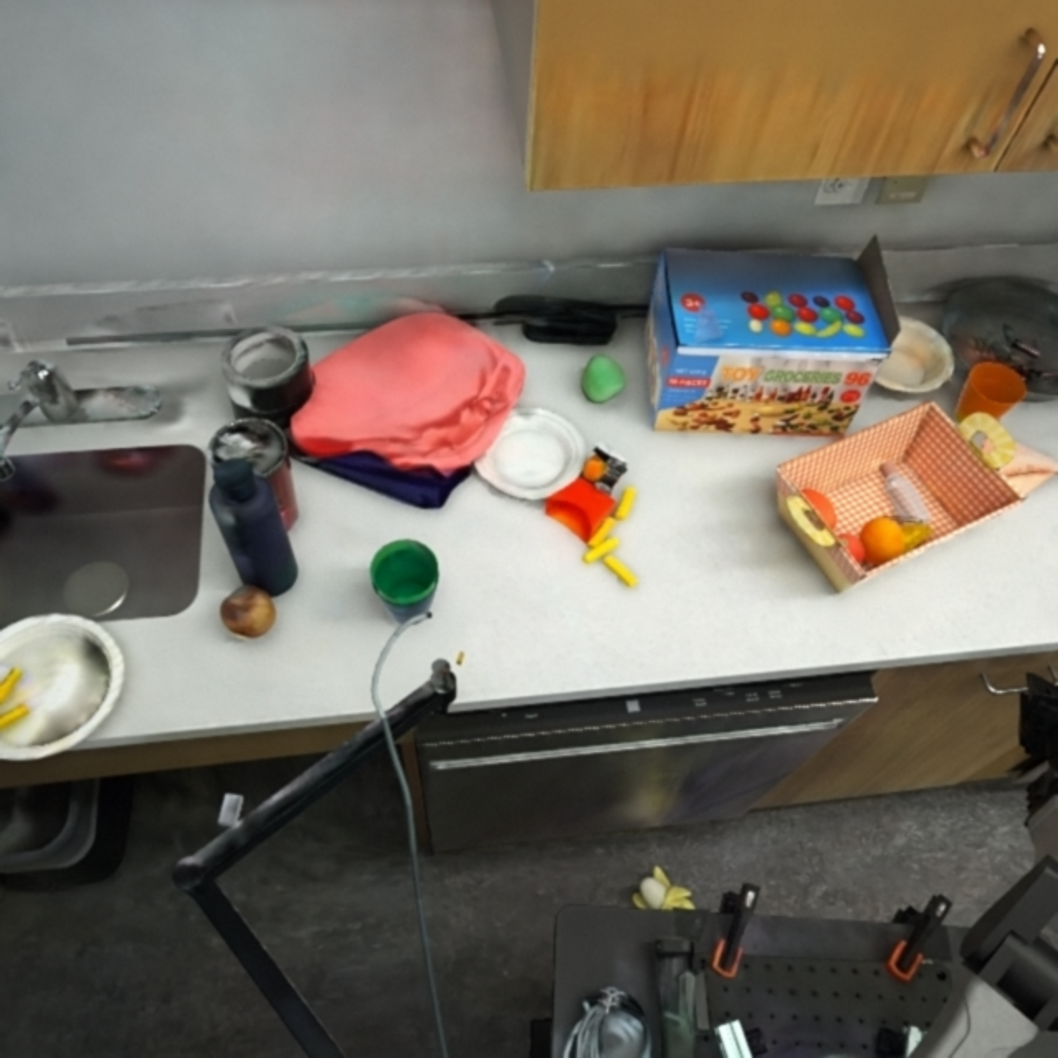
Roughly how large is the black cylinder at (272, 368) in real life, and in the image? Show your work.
Actual size: about 11.5 cm
Endpoints: (221, 368), (310, 368)
Size in the image = 310 - 221 = 89 px
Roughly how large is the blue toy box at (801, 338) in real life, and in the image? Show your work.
Actual size: about 34.6 cm
Endpoints: (645, 350), (898, 332)
Size in the image = sqrt((898 - 645)^2 + (350 - 332)^2) = 254 px
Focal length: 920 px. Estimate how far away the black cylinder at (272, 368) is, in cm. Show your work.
Depth = focal length * actual size / size in the image = 920 * 11.5 / 89 = 118.9 cm
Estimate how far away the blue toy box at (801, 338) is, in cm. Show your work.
Depth = focal length * actual size / size in the image = 920 * 34.6 / 254 = 125.3 cm
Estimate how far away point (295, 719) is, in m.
1.07
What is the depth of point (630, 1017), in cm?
103.7
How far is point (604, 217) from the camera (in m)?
1.30
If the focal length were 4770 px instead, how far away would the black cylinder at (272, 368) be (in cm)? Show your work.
Depth = focal length * actual size / size in the image = 4770 * 11.5 / 89 = 616.3 cm
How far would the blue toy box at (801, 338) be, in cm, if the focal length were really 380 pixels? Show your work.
Depth = focal length * actual size / size in the image = 380 * 34.6 / 254 = 51.8 cm
